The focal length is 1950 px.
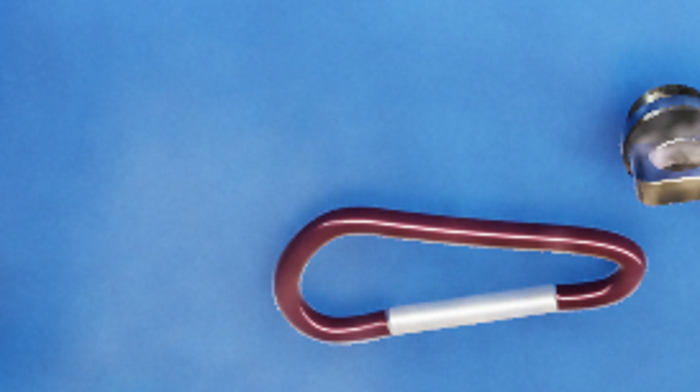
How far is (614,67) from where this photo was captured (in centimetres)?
22.3

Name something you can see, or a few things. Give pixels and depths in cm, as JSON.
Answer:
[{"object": "dark red carabiner clip", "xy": [534, 234], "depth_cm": 23.5}]

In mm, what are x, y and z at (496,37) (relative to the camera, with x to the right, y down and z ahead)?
(17, -18, 221)

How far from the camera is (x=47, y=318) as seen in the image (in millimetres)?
247

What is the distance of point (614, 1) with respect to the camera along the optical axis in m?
0.218

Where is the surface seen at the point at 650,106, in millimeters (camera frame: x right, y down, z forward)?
(34, -10, 221)

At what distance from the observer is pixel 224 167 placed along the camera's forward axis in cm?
23.2

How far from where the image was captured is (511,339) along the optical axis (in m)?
0.250

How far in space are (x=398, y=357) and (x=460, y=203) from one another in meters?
0.026

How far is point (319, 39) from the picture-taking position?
22.1 cm

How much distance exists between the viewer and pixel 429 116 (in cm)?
22.8

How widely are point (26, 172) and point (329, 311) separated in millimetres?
42

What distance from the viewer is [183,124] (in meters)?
0.228

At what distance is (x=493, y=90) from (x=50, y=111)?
0.169ft
